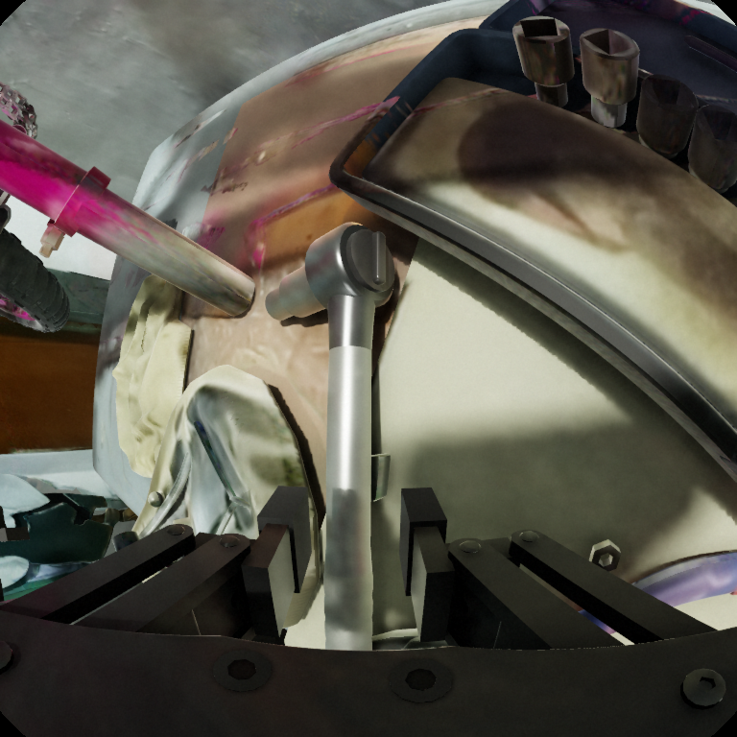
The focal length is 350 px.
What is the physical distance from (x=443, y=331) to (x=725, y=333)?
9.6 centimetres

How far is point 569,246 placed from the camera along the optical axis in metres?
0.09

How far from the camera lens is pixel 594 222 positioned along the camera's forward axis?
0.08 metres

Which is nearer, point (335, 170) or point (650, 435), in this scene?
point (650, 435)

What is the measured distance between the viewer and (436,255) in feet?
0.42

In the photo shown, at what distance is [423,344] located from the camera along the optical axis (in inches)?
4.98

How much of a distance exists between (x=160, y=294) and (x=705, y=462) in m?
0.33

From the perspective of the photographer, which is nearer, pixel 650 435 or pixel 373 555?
pixel 650 435

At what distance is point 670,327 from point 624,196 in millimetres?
42

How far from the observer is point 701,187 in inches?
2.44

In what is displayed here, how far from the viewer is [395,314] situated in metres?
0.13

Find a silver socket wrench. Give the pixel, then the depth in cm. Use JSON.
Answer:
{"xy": [335, 265], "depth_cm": 11.5}

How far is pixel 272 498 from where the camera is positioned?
6.7 centimetres

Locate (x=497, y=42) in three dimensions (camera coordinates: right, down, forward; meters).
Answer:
(0.055, -0.138, 0.093)

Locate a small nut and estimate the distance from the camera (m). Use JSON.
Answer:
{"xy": [610, 561], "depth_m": 0.081}

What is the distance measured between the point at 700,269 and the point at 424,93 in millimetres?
125

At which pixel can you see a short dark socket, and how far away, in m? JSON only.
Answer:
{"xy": [658, 115], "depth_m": 0.060}

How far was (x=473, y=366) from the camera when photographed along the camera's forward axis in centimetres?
11.7

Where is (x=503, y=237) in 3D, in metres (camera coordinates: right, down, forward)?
(0.041, -0.040, 0.096)
